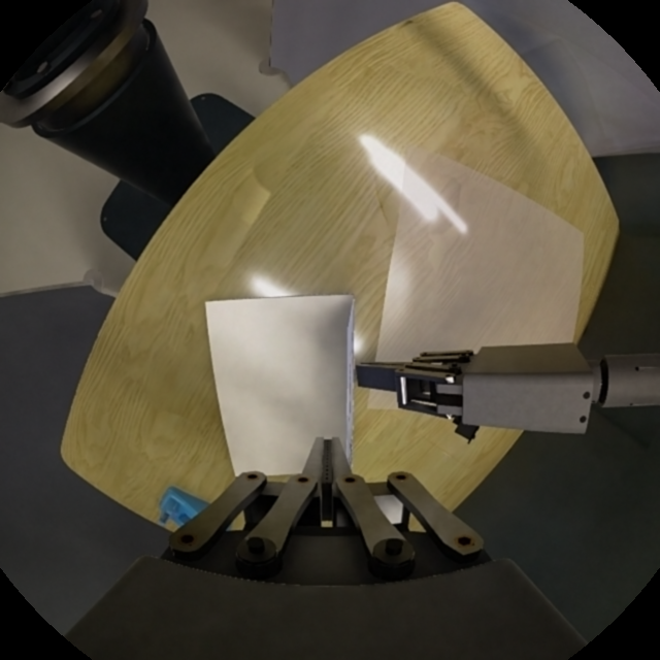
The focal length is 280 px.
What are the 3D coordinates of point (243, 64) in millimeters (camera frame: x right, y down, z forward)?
(-354, -1093, 744)

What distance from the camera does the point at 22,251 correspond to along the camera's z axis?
686 mm

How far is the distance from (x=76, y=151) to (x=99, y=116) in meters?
0.068

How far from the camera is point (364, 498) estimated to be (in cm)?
8.3

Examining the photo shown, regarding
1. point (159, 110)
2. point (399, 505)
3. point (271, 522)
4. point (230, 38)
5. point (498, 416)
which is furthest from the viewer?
point (230, 38)

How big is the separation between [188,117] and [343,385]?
0.390 metres

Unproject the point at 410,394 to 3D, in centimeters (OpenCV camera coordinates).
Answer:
(6.9, 5.5, 22.8)

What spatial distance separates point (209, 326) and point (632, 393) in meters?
0.365

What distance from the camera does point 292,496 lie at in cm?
8.5

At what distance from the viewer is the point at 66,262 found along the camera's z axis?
77.3cm

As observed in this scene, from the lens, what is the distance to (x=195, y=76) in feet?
2.348

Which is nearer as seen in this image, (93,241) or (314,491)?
(314,491)

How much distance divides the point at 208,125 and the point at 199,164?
15.86 inches

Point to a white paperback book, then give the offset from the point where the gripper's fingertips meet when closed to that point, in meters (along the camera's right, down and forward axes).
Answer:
(263, 355), offset (-0.064, -0.051, 0.114)

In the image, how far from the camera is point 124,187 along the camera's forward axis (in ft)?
1.904

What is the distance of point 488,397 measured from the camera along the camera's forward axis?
16.5 cm

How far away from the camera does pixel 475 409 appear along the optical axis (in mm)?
172
